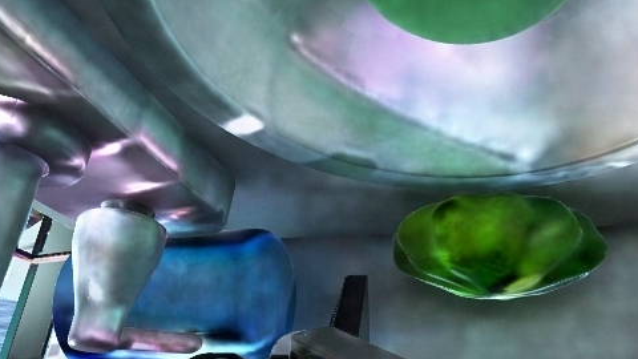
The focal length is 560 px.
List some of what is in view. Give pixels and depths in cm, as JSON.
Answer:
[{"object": "green toy vegetable", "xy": [489, 257], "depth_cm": 18.0}]

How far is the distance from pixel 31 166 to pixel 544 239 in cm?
15.0

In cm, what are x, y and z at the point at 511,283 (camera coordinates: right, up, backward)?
(6.6, -3.6, -18.5)

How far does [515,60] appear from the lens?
0.618 ft

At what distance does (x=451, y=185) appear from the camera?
195 mm

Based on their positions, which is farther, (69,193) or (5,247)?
(69,193)

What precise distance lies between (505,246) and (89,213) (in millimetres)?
133

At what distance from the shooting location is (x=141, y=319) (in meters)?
0.209

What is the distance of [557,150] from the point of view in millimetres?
177

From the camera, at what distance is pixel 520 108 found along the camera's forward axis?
0.188m

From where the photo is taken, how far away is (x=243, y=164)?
0.201 metres

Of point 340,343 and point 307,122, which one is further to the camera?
point 307,122

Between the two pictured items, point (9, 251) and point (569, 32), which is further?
point (569, 32)

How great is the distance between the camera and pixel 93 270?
183 millimetres

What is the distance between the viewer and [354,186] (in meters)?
0.208

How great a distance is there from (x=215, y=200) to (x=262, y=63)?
0.052 metres

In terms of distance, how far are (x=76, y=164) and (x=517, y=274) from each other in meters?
0.137

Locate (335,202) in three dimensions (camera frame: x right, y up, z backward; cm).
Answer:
(0.7, -0.9, -22.2)
